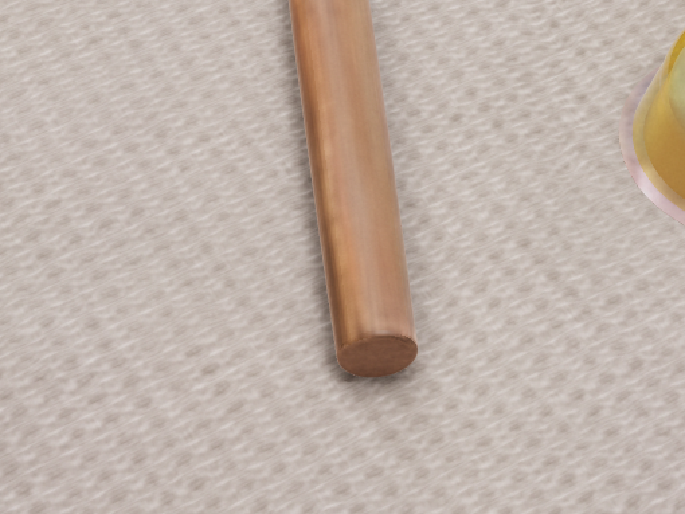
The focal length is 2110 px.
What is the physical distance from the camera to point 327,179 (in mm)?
674

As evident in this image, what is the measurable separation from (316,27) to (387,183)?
0.067m

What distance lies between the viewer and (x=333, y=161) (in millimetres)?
676

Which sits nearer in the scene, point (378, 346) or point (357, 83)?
point (378, 346)

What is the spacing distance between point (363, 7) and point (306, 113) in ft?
0.155

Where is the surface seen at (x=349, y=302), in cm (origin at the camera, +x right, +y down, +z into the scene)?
(0.2, 1.4, 64.6)

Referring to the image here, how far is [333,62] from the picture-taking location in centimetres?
69.7

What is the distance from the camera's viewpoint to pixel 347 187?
668 millimetres

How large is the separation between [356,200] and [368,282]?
1.23 inches

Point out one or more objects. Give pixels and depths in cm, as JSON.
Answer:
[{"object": "brown wooden rolling pin", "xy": [371, 273], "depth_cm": 64.9}]

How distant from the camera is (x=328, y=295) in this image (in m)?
0.659

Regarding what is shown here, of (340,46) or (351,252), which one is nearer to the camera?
(351,252)

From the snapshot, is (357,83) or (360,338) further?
(357,83)

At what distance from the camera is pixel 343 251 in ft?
2.154

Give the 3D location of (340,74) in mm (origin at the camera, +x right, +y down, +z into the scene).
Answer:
(-1, -60, 694)

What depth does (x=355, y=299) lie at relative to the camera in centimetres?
64.5

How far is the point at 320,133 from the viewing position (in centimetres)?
68.5
